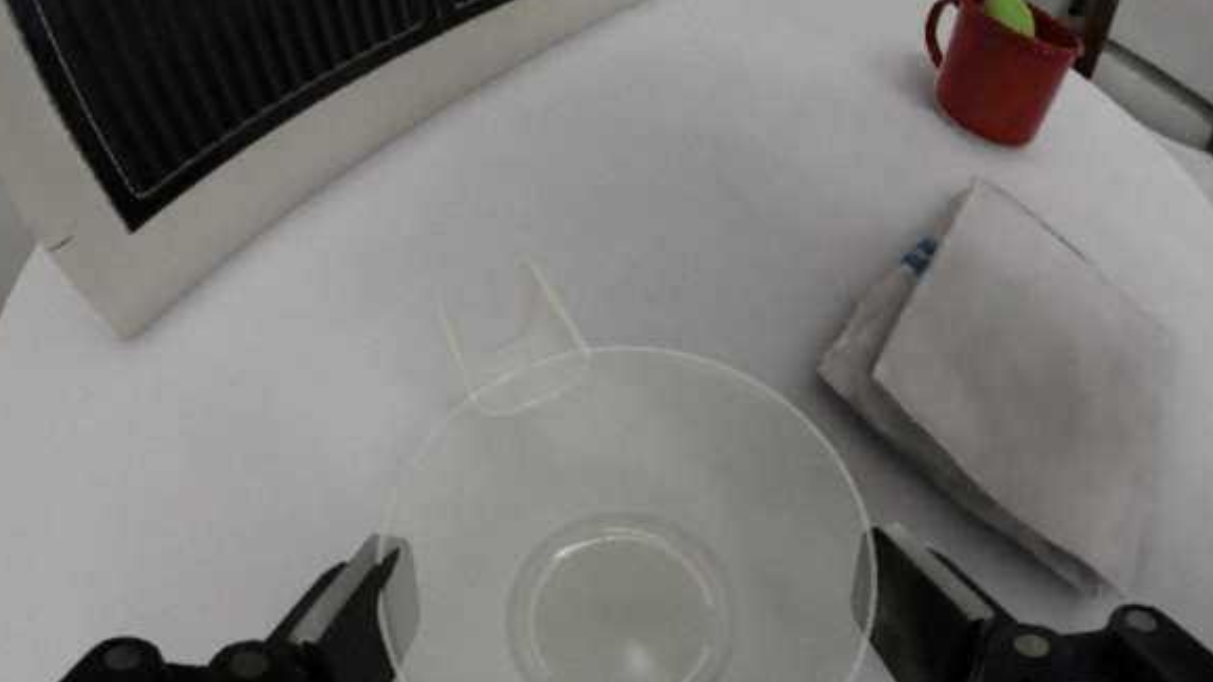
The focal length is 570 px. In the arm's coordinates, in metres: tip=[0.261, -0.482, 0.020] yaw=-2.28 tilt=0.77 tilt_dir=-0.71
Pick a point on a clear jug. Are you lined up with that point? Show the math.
Clear jug: at (538, 548)
Going straight down, the gripper lands at: (630, 591)
Error right in the picture ≈ -0.027 m
Error up in the picture ≈ 0.012 m
Picture right, in the arm's axes = (cos(yaw), sin(yaw)) = (cos(-2.28), sin(-2.28)) = (-0.651, -0.759)
Picture up, in the arm's axes = (-sin(yaw), cos(yaw)) = (0.759, -0.651)
Move = error right * picture right + error up * picture up = -0.027 * (-0.651, -0.759) + 0.012 * (0.759, -0.651) = (0.027, 0.013) m
Goal = tip + move = (0.261, -0.482) + (0.027, 0.013) = (0.288, -0.469) m
Length of the move = sqrt(0.027^2 + 0.013^2) = 0.030 m
Lined up (within 0.02 m)? 0.030 >= 0.02, so no
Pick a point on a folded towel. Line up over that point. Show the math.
Folded towel: at (1020, 324)
Going straight down, the gripper lands at: (630, 591)
Error right in the picture ≈ 0.158 m
Error up in the picture ≈ 0.080 m
Picture right, in the arm's axes = (cos(yaw), sin(yaw)) = (cos(-2.28), sin(-2.28)) = (-0.651, -0.759)
Picture up, in the arm's axes = (-sin(yaw), cos(yaw)) = (0.759, -0.651)
Move = error right * picture right + error up * picture up = 0.158 * (-0.651, -0.759) + 0.080 * (0.759, -0.651) = (-0.042, -0.172) m
Goal = tip + move = (0.261, -0.482) + (-0.042, -0.172) = (0.219, -0.654) m
Length of the move = sqrt((-0.042)^2 + (-0.172)^2) = 0.177 m
Lined up already (within 0.02 m)? 0.177 >= 0.02, so no
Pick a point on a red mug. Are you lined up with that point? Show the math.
Red mug: at (979, 82)
Going straight down, the gripper lands at: (630, 591)
Error right in the picture ≈ 0.218 m
Error up in the picture ≈ 0.249 m
Picture right, in the arm's axes = (cos(yaw), sin(yaw)) = (cos(-2.28), sin(-2.28)) = (-0.651, -0.759)
Picture up, in the arm's axes = (-sin(yaw), cos(yaw)) = (0.759, -0.651)
Move = error right * picture right + error up * picture up = 0.218 * (-0.651, -0.759) + 0.249 * (0.759, -0.651) = (0.047, -0.328) m
Goal = tip + move = (0.261, -0.482) + (0.047, -0.328) = (0.308, -0.810) m
Length of the move = sqrt(0.047^2 + (-0.328)^2) = 0.331 m
Lined up (within 0.02 m)? 0.331 >= 0.02, so no
